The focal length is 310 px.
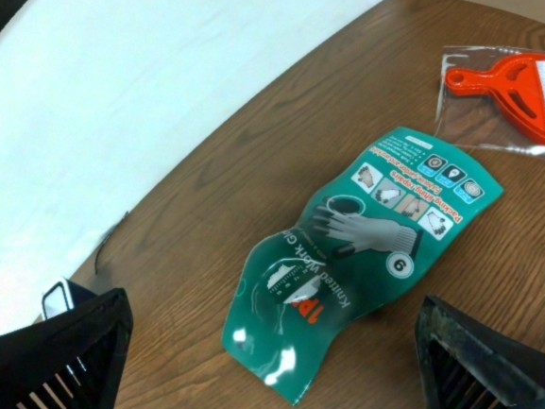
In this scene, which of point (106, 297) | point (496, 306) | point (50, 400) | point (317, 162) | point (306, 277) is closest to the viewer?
point (50, 400)

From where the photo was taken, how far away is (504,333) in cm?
17.4

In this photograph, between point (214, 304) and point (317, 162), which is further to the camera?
point (317, 162)

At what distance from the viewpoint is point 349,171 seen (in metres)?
0.309

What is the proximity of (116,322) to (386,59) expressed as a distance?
459mm

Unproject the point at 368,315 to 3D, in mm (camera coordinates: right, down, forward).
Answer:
(81, 93, 239)

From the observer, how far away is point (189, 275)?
0.364 m

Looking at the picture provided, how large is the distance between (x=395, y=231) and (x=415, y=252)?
25 millimetres

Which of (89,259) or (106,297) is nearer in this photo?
(106,297)

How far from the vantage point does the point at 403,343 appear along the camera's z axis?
8.37 inches

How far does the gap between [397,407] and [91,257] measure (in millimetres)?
551

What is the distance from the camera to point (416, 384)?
190 mm

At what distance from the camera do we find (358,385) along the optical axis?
0.211 m

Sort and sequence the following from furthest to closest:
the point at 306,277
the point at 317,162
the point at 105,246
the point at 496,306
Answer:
the point at 105,246, the point at 317,162, the point at 306,277, the point at 496,306

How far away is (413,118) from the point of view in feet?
1.063

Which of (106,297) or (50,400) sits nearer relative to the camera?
(50,400)

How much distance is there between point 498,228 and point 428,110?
165 mm

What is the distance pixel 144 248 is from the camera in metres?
0.439

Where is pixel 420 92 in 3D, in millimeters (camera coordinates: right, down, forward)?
(185, -140, 339)

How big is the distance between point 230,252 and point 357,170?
0.168 meters

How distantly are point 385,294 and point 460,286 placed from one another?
6.6cm

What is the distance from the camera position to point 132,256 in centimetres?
44.4

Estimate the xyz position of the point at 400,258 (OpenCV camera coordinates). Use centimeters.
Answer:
(10.2, 4.2, 22.9)
